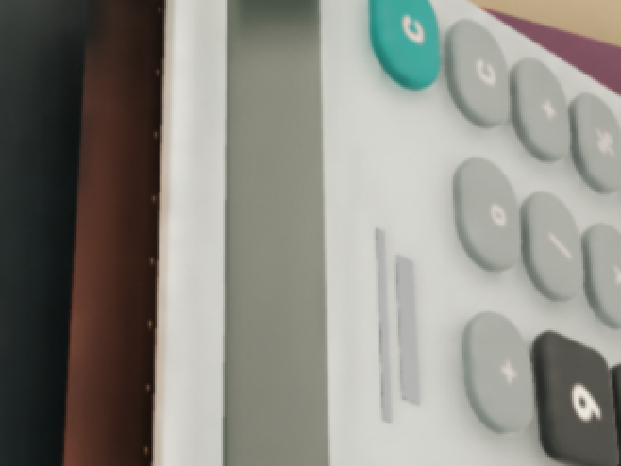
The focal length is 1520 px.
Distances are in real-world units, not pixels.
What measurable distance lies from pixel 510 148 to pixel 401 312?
0.04 metres

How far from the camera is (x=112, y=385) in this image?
150mm

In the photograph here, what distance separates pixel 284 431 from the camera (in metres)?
0.15

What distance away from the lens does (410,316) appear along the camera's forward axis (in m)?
0.18

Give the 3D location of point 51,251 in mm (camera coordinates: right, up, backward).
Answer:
(-31, -2, -184)

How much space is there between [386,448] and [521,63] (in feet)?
0.23

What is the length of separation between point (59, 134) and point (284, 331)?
49 mm

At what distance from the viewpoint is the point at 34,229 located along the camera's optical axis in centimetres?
18.4

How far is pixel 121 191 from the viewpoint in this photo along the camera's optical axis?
0.16 m

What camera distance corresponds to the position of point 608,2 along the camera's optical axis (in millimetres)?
305

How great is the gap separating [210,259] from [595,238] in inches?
3.32

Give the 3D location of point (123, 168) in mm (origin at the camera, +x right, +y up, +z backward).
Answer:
(-20, 7, -161)

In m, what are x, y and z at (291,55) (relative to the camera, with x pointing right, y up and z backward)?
(-0.002, 0.020, -0.178)

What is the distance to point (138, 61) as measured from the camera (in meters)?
0.16

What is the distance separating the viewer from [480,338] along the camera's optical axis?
188 mm

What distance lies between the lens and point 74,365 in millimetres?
161
